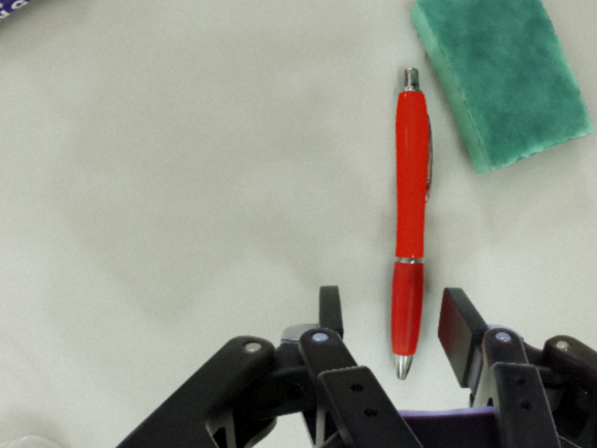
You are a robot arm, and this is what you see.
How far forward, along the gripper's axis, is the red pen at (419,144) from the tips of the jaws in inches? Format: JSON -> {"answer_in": 1.1}
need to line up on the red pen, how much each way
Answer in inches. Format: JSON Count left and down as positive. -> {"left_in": -0.6, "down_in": -2.4}
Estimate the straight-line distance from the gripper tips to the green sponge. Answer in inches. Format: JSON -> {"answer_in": 4.2}
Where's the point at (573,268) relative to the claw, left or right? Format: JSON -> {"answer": "right"}
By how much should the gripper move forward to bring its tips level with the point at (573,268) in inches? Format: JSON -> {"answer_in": 1.1}
